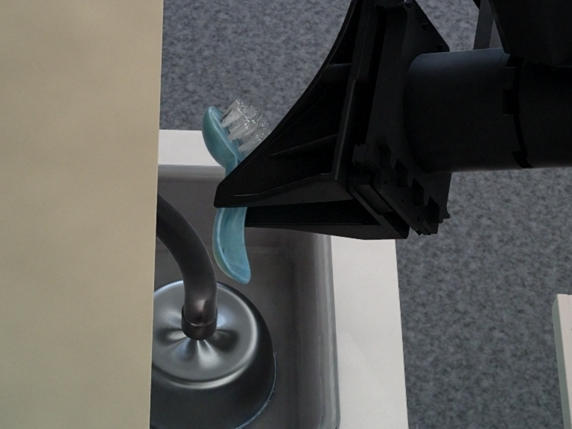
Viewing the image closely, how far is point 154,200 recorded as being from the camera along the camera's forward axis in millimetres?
661

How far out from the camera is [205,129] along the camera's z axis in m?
0.819

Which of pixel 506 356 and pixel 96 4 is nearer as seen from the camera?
pixel 96 4

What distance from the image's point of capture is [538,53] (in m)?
0.702

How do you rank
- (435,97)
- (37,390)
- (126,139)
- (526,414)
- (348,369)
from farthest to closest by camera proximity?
(526,414) → (348,369) → (435,97) → (126,139) → (37,390)

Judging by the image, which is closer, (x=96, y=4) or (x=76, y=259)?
(x=76, y=259)

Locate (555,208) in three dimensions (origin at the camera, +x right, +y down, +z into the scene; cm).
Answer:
(33.0, -0.7, 202.0)

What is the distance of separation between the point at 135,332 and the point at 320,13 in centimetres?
158.9

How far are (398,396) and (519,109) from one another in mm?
417

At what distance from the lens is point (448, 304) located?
1.927 metres

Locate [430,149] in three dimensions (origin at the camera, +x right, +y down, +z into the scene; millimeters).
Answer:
(66, -30, 760)

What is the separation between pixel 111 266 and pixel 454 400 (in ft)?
4.110

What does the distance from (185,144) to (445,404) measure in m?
0.723

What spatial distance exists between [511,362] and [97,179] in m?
1.280

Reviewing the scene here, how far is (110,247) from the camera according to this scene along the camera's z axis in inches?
25.44

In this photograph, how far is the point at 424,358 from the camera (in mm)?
1882

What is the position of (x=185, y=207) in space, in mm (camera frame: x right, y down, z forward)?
(-75, -5, 1221)

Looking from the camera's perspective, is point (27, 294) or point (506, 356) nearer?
point (27, 294)

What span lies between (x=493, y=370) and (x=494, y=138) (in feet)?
3.821

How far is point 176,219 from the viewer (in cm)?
97.0

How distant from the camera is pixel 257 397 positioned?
115.6cm

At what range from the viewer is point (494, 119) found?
73.9cm

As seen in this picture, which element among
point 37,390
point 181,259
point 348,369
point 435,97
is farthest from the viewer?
point 348,369
